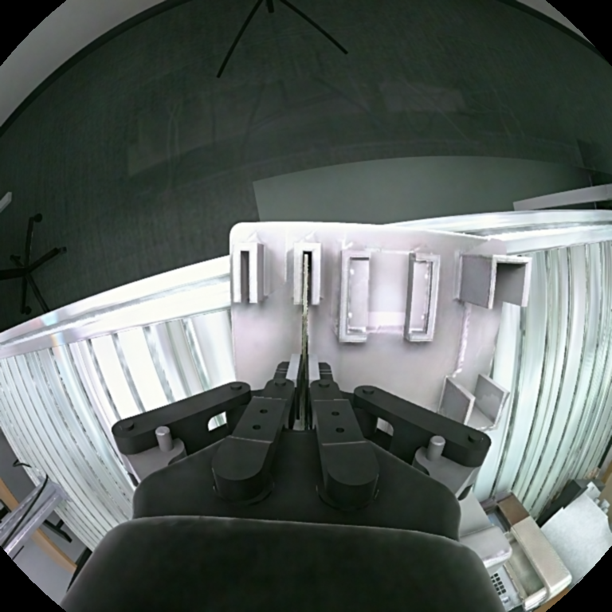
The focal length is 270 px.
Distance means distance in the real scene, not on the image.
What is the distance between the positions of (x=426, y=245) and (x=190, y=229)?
3.348 feet

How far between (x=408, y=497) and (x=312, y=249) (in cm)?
12.6

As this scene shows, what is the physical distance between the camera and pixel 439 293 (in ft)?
0.570

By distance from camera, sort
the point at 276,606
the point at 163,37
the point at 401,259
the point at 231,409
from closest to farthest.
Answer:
1. the point at 276,606
2. the point at 231,409
3. the point at 401,259
4. the point at 163,37

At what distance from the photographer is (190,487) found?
51 millimetres

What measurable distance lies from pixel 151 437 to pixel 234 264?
10.5 centimetres

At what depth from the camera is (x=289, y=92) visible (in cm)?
87.0

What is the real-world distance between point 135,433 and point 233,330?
0.390ft

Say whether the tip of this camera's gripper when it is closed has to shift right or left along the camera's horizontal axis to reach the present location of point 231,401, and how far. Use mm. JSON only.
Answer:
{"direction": "left", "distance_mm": 28}

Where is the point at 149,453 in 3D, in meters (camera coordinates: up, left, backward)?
(-0.048, 0.051, -0.067)

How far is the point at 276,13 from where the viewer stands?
0.762 meters

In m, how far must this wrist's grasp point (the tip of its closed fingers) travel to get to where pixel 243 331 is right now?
0.058

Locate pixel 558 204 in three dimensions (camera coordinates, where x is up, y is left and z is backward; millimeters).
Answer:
(391, -971, -649)

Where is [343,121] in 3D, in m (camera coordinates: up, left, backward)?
(0.741, -0.149, -0.893)

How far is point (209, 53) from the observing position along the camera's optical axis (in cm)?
81.8

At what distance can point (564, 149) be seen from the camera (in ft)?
2.739

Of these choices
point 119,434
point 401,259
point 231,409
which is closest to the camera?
point 119,434

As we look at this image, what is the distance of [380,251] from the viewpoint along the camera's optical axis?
17.0 centimetres

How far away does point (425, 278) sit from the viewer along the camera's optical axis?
0.163 meters

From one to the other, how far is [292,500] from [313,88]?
1.258 m

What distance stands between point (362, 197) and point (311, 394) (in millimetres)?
985

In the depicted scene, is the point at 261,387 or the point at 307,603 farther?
the point at 261,387

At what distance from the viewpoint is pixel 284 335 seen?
0.596 ft

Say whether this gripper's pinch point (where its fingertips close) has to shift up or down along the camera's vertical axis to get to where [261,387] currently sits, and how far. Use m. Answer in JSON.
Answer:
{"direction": "down", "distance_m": 0.022}

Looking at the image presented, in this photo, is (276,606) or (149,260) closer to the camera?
(276,606)

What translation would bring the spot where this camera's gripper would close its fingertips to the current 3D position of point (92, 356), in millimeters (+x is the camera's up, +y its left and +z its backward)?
(-11, 209, -52)

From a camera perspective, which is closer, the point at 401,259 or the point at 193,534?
the point at 193,534
